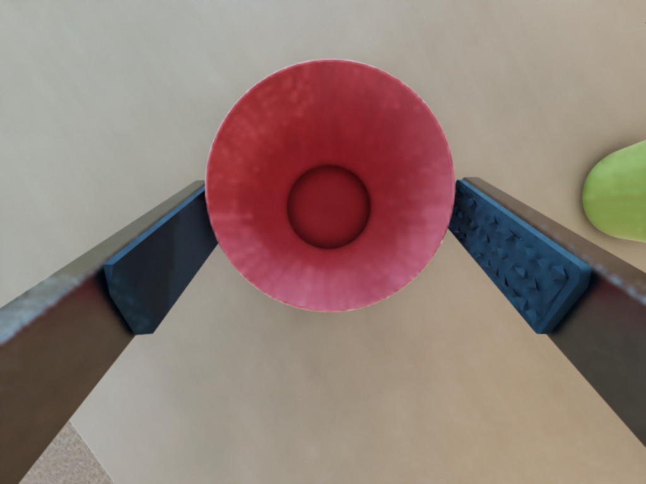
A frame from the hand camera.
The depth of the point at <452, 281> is 16.0cm.
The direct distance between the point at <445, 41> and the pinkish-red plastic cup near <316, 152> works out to 10.7cm.
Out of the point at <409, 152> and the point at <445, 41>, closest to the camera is the point at <409, 152>.
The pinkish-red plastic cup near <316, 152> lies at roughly 13.4cm from the camera.
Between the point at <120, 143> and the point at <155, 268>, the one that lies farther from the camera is the point at <120, 143>.
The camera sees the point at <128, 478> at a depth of 17.4cm.
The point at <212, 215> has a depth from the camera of 7.7cm.
